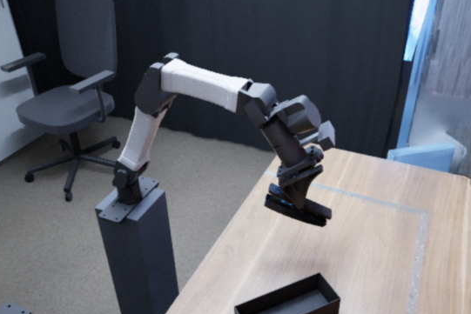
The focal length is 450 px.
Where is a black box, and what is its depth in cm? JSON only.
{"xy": [292, 299], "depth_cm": 96.7}
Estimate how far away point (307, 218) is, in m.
1.020
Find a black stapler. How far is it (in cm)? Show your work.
Location: (279, 201)
Edge pixels: (266, 194), (326, 220)
Size in pixels = sqrt((326 - 266)**2 + (220 - 194)**2) = 65 px
Real size ~ 14.8 cm
Distance = focal length * real size / size in pixels = 450 * 14.8 / 65 = 102.5 cm
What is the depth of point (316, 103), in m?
2.696
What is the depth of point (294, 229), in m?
1.155
